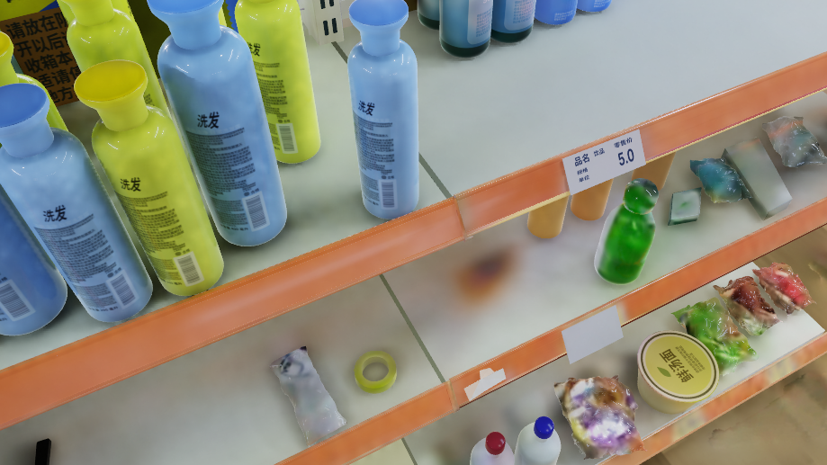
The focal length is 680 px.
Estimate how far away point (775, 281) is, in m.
1.480
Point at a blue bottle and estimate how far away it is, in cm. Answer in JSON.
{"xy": [212, 109], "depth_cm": 44.5}
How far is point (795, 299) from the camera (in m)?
1.448
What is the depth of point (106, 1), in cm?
48.7
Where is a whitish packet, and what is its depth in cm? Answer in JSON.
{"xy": [307, 399], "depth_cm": 79.9}
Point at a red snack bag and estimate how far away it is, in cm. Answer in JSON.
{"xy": [795, 296], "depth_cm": 144.8}
